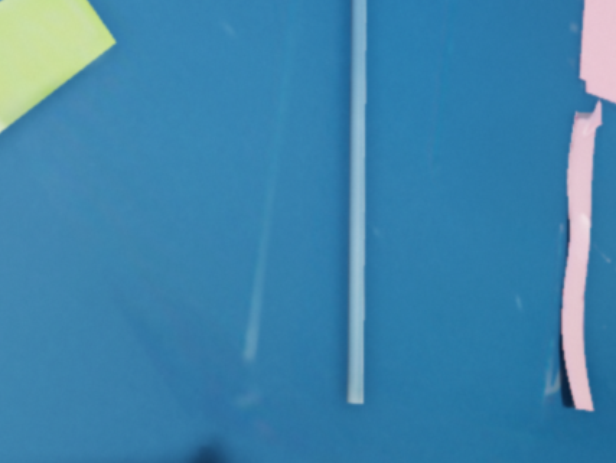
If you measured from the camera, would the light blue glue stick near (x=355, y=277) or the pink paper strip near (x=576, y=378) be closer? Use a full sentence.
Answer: When the light blue glue stick near (x=355, y=277) and the pink paper strip near (x=576, y=378) are compared by distance to the camera, the closer is the light blue glue stick.
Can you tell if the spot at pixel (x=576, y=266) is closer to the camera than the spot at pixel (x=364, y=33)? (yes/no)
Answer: no
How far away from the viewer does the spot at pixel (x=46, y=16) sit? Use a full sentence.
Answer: Judging by eye, the spot at pixel (x=46, y=16) is 13.0 inches from the camera.
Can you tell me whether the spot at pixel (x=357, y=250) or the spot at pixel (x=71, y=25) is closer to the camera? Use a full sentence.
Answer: Of the spot at pixel (x=357, y=250) and the spot at pixel (x=71, y=25), the shallower in depth is the spot at pixel (x=71, y=25).
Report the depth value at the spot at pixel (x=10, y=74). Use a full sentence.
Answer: Looking through the camera, the spot at pixel (x=10, y=74) is about 12.6 inches away.
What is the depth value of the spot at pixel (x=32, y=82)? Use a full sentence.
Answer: From where the picture was taken, the spot at pixel (x=32, y=82) is about 12.8 inches away.
